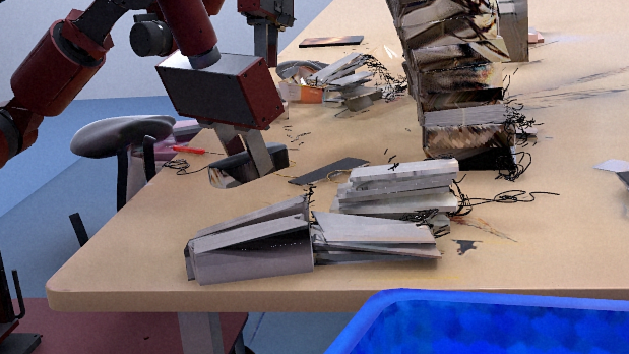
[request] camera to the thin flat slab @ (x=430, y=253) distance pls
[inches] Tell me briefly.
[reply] Looks like 35.6 inches.
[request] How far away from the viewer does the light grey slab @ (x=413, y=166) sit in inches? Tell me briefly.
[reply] Roughly 40.5 inches.
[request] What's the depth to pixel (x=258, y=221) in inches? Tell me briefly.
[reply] Looks like 37.6 inches.
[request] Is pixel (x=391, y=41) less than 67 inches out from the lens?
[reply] no
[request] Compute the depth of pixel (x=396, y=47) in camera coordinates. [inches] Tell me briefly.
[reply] 84.7 inches.
